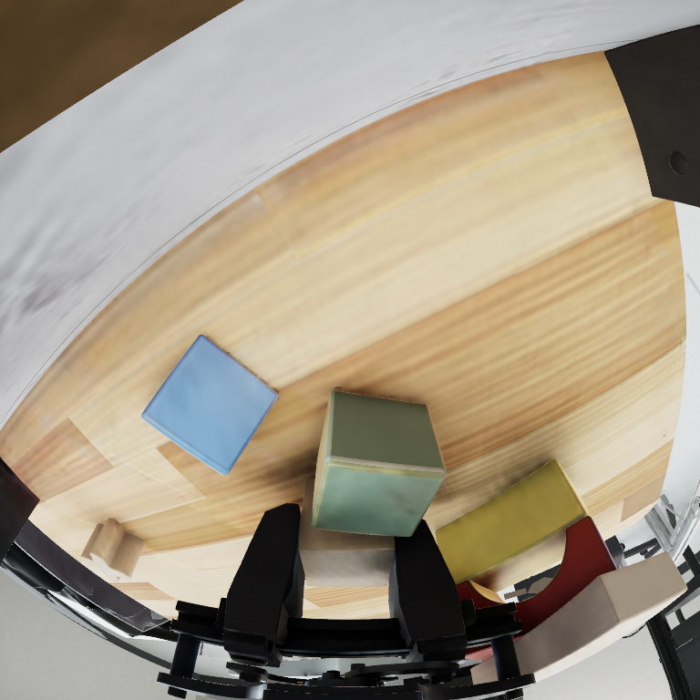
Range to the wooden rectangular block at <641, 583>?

5.0 cm.

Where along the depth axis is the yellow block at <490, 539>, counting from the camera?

11.3 cm.

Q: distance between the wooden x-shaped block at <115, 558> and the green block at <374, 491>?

15.6 cm.

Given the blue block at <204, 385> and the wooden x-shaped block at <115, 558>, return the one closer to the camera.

The blue block.

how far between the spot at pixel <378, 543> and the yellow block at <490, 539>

5.0 cm.

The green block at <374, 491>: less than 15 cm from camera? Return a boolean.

True

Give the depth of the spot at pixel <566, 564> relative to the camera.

8.4 cm.

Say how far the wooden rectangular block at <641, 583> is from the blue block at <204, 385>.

12.6 cm.

